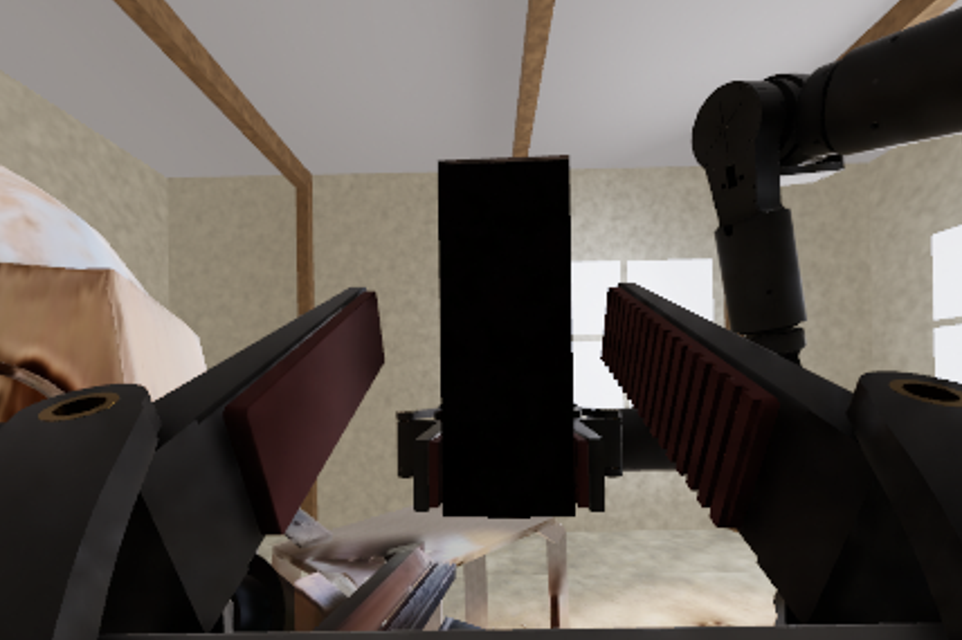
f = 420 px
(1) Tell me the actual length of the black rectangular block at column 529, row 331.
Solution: 12.2 cm.
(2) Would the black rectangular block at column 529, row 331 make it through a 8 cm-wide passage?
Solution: yes
